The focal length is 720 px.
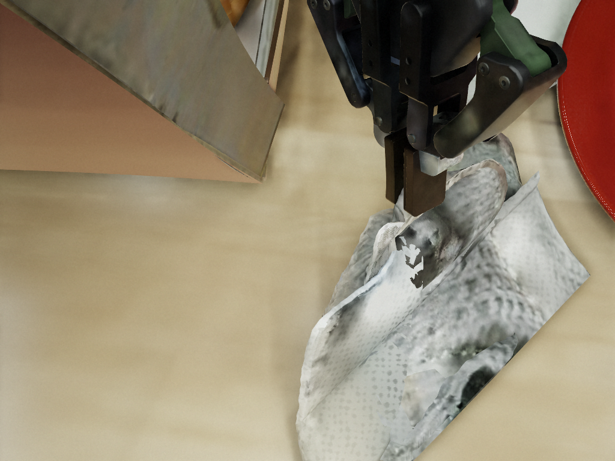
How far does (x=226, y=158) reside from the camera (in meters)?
0.344

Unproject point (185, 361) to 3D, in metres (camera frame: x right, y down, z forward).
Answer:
(-0.069, 0.073, 0.404)

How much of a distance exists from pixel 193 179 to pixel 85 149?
0.103m

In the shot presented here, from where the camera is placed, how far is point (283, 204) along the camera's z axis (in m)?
0.430

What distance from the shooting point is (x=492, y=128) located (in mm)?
278

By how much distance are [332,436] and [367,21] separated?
0.665 feet

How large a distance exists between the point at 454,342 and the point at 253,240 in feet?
0.426

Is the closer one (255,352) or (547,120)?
(255,352)

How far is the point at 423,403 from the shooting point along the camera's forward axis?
36.9 cm

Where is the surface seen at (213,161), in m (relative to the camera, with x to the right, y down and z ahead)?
(-0.045, -0.033, 0.347)

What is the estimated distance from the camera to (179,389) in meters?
0.398

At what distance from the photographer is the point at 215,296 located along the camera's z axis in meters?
0.415

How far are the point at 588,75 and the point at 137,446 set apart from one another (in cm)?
32.6

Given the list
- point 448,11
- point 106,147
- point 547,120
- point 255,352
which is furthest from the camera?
point 547,120

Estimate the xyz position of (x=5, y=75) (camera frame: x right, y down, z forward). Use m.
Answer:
(-0.092, -0.047, 0.219)

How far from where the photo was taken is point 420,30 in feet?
0.897

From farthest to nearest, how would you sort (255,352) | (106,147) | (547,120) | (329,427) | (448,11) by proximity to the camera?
1. (547,120)
2. (255,352)
3. (329,427)
4. (106,147)
5. (448,11)

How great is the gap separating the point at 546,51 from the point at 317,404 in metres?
0.205

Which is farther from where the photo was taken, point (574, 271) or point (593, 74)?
point (593, 74)

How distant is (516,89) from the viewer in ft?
0.827

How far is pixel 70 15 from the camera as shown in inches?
6.99

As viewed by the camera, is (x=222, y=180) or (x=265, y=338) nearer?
(x=265, y=338)

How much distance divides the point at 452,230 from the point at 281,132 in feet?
0.435
